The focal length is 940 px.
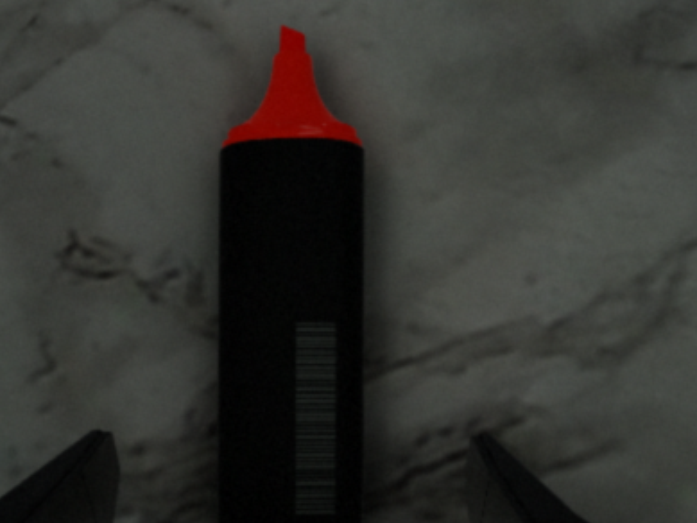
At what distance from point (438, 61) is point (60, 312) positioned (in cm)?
8.9

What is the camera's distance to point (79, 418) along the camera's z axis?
0.559ft

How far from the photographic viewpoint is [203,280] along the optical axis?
0.581 feet

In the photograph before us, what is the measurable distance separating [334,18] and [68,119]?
5.8cm

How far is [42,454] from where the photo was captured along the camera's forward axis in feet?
0.554

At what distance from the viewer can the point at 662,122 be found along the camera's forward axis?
18.4cm

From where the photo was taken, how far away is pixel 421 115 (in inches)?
7.31

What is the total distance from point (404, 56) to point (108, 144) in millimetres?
62

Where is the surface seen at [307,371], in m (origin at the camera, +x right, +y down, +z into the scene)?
(-0.007, 0.018, 0.158)

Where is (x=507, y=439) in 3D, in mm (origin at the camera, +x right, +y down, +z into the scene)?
(28, 31, 168)

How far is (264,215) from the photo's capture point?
164 millimetres

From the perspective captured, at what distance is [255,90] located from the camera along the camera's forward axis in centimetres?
18.8

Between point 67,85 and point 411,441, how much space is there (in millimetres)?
98

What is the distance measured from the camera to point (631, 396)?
0.170 m
